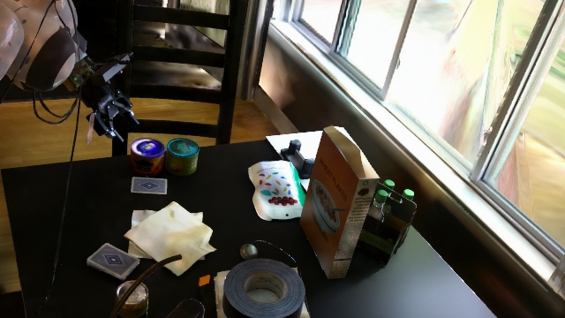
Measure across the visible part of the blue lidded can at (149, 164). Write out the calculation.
True span: about 8.4 cm
Opposite edges: (129, 163), (163, 165)
Span in the image = sqrt((163 - 129)^2 + (165 - 163)^2) = 34 px
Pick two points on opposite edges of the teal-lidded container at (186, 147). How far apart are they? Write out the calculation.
True span: about 8.3 cm
Opposite edges: (167, 147), (198, 147)
Span in the image = 198 - 167 = 31 px
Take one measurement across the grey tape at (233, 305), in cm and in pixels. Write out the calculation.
True span: about 15.4 cm
Opposite edges: (223, 288), (304, 288)
Span in the image = 304 - 223 = 81 px
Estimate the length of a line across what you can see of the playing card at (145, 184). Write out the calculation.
True span: about 8.7 cm
Opposite edges: (131, 184), (166, 186)
Span in the image = sqrt((166 - 131)^2 + (186 - 184)^2) = 35 px
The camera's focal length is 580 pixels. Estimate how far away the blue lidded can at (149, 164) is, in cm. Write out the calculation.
Distance from the camera = focal length * true span / span in the image = 580 * 8.4 / 34 = 143.3 cm
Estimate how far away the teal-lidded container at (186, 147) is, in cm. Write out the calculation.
Distance from the camera = focal length * true span / span in the image = 580 * 8.3 / 31 = 155.3 cm
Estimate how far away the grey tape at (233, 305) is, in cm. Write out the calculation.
Distance from the camera = focal length * true span / span in the image = 580 * 15.4 / 81 = 110.3 cm
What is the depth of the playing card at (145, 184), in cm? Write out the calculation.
Distance from the camera = focal length * true span / span in the image = 580 * 8.7 / 35 = 144.2 cm
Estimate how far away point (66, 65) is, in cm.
93.6
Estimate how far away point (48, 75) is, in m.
0.915
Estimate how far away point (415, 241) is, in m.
1.489
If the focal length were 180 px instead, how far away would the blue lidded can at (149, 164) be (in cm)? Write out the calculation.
Distance from the camera = focal length * true span / span in the image = 180 * 8.4 / 34 = 44.5 cm
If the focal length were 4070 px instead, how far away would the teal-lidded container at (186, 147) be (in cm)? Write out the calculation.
Distance from the camera = focal length * true span / span in the image = 4070 * 8.3 / 31 = 1089.7 cm
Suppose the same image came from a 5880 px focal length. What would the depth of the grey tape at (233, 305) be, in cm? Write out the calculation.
Distance from the camera = focal length * true span / span in the image = 5880 * 15.4 / 81 = 1117.9 cm
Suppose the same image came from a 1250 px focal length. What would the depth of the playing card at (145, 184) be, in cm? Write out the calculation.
Distance from the camera = focal length * true span / span in the image = 1250 * 8.7 / 35 = 310.7 cm
